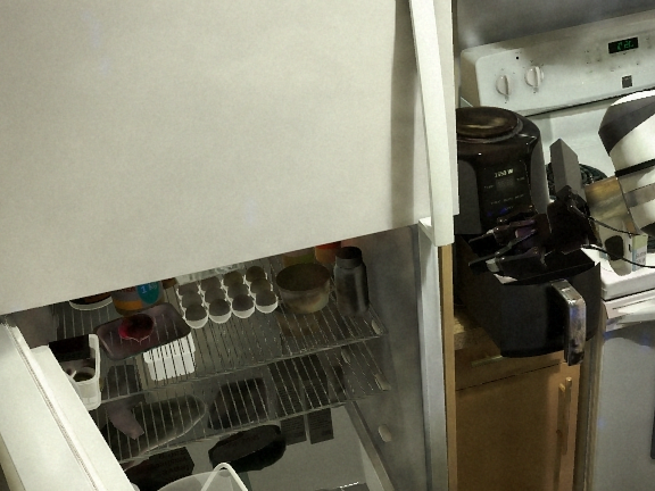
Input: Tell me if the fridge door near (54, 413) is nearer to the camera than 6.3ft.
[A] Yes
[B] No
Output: A
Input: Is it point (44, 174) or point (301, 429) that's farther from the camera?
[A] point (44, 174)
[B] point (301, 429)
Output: B
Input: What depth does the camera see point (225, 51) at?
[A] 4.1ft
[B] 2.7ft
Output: A
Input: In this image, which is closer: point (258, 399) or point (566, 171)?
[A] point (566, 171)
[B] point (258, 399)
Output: A
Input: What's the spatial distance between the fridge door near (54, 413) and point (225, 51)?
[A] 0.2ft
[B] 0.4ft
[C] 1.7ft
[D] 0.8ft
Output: C
